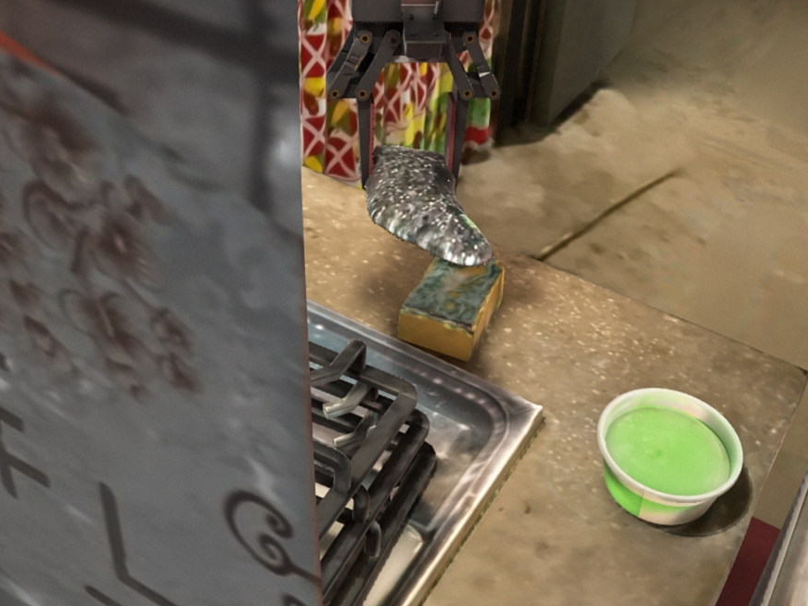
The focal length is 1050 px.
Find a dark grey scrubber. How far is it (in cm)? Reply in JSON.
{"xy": [424, 181], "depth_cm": 77.2}
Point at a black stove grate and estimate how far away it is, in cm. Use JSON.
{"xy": [372, 553], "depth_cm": 77.5}
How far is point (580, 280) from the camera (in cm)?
109.1
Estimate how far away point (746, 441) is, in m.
0.932
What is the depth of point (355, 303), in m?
1.041
